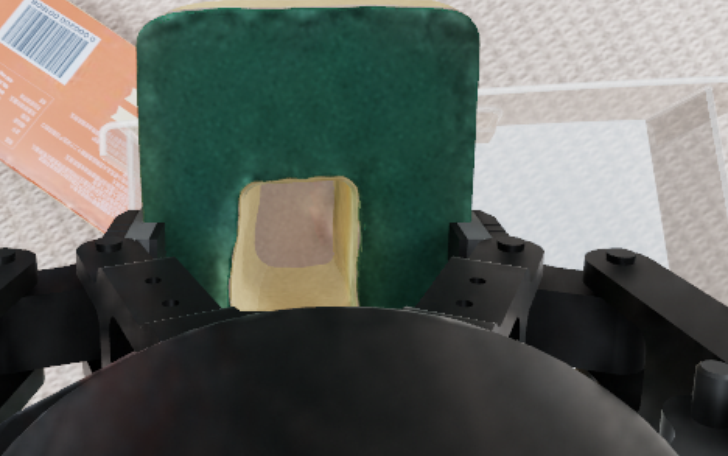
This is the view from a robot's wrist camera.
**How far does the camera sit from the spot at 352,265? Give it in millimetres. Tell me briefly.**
Maybe 177 mm.

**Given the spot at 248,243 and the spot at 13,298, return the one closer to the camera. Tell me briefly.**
Closer: the spot at 13,298

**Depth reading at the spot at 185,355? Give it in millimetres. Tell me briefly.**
64 mm from the camera.

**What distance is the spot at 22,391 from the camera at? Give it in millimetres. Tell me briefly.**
Maybe 142 mm.

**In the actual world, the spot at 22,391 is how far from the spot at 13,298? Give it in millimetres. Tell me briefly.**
Around 18 mm.

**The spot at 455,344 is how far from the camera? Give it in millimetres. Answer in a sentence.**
I'd estimate 65 mm.

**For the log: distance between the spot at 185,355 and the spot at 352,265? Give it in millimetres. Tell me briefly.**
Close to 114 mm.

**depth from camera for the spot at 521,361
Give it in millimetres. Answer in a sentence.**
The depth is 66 mm.

